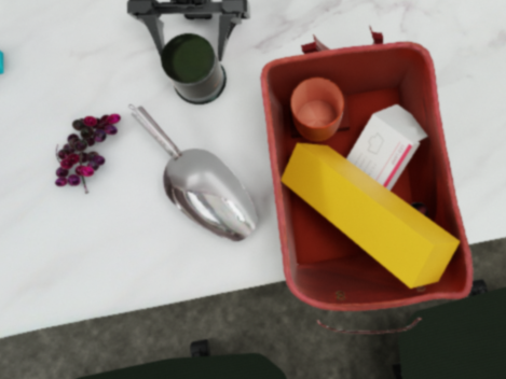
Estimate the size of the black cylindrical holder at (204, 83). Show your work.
Actual size ≈ 12.8 cm
Edge pixels: (175, 36), (211, 101)
Size in pixels = √((211 - 175)² + (101 - 36)²) = 74 px
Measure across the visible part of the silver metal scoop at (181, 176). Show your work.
Actual size ≈ 9.4 cm
Edge pixels: (165, 193), (208, 150)
Size in pixels = √((208 - 165)² + (193 - 150)²) = 61 px
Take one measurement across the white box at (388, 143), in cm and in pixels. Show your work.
Actual size ≈ 8.6 cm
Edge pixels: (364, 127), (409, 158)
Size in pixels = √((409 - 364)² + (158 - 127)²) = 55 px
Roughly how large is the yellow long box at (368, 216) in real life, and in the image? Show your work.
Actual size ≈ 28.6 cm
Edge pixels: (289, 159), (444, 271)
Size in pixels = √((444 - 289)² + (271 - 159)²) = 191 px
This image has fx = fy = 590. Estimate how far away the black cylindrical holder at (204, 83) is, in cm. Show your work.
Distance from the camera = focal length · actual size / size in pixels = 590 · 12.8 / 74 = 102.1 cm
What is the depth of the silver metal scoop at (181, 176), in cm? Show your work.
Distance from the camera = focal length · actual size / size in pixels = 590 · 9.4 / 61 = 90.9 cm
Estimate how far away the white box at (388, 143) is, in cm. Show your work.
Distance from the camera = focal length · actual size / size in pixels = 590 · 8.6 / 55 = 92.3 cm
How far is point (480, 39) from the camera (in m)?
1.047
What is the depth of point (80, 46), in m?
1.017
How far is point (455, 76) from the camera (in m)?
1.029
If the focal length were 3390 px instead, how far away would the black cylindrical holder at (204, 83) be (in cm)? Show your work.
Distance from the camera = focal length · actual size / size in pixels = 3390 · 12.8 / 74 = 586.4 cm
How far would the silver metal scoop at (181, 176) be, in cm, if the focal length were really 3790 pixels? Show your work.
Distance from the camera = focal length · actual size / size in pixels = 3790 · 9.4 / 61 = 584.0 cm
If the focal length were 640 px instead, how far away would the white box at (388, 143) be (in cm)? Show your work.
Distance from the camera = focal length · actual size / size in pixels = 640 · 8.6 / 55 = 100.1 cm
